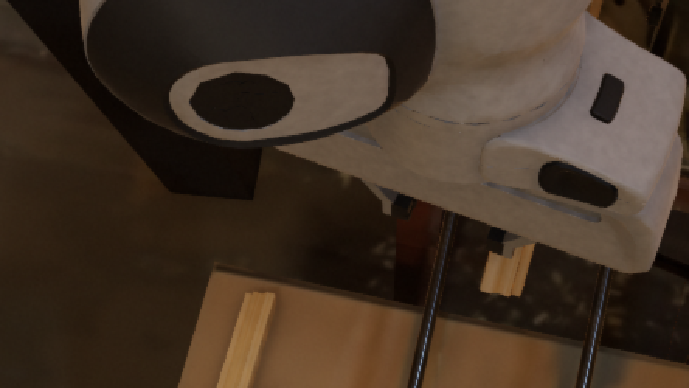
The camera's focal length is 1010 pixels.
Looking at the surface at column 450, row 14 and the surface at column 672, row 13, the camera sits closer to the surface at column 450, row 14.
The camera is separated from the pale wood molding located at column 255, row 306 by 72.3 centimetres.
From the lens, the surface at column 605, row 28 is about 40.6 centimetres away.
